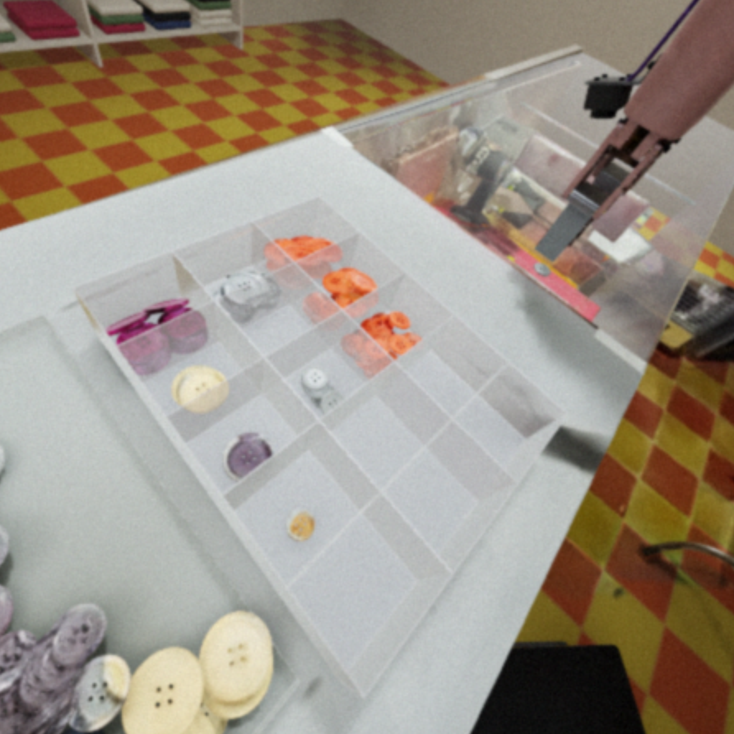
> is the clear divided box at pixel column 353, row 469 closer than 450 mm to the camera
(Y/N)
Y.
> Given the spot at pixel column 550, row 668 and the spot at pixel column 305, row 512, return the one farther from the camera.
The spot at pixel column 550, row 668, by depth.
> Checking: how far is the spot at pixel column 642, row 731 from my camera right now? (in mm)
Looks like 861 mm.
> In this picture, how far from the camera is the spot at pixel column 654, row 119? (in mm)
Roughly 233 mm from the viewpoint.
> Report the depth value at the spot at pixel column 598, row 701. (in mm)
About 865 mm from the camera.
